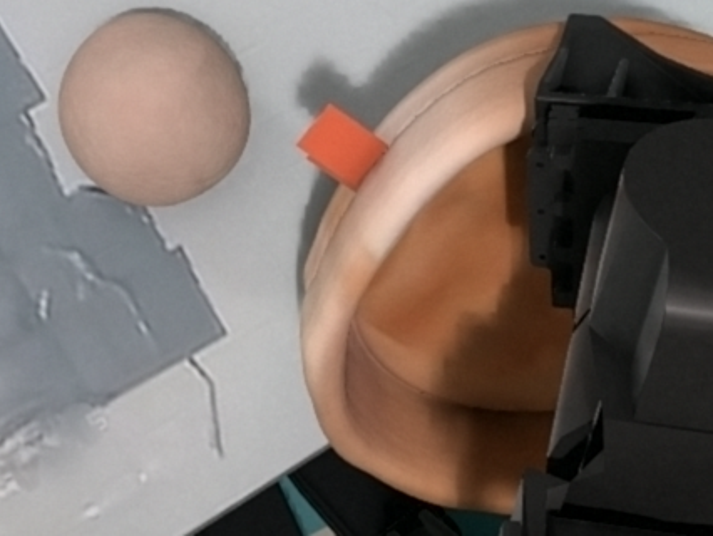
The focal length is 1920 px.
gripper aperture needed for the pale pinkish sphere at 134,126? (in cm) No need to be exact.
about 8 centimeters

